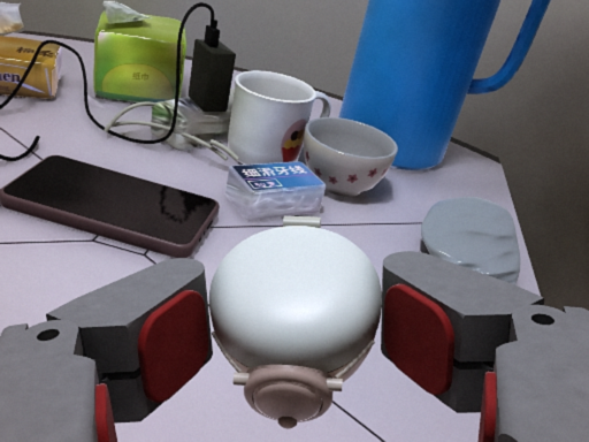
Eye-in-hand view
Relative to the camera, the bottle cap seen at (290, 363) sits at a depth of 189 mm.
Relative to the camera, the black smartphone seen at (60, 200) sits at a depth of 496 mm.
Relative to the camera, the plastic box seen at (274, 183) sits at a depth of 560 mm.
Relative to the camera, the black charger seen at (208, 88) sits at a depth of 634 mm.
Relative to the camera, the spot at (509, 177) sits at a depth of 1165 mm.
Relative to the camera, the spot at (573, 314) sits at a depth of 166 mm.
